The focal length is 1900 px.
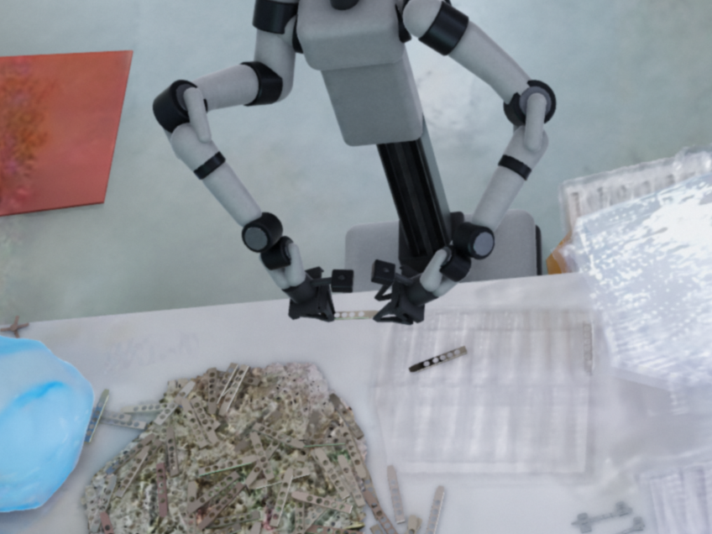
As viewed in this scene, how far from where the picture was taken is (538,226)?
189.99 inches

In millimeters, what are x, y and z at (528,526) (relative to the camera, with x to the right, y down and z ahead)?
(318, 479, 3490)

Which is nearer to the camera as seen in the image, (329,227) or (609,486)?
(609,486)

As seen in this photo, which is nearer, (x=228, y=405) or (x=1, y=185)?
(x=228, y=405)

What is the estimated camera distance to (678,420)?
139.82 inches

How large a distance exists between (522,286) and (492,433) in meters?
0.340

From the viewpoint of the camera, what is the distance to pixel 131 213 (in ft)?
16.794

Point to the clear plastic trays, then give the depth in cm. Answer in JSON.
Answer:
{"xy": [441, 416], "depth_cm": 365.2}

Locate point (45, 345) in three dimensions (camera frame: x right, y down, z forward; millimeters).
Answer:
(-645, 163, 3947)

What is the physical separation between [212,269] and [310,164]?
0.403 metres

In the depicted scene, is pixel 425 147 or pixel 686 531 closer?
pixel 686 531

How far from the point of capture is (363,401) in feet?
12.184

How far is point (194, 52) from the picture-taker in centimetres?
540.7

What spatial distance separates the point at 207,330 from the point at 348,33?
0.690 metres

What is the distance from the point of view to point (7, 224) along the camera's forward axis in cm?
518.5

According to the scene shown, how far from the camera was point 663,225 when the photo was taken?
359.9 cm

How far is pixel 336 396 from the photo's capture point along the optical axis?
3718 mm

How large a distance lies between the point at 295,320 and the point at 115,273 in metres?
1.271
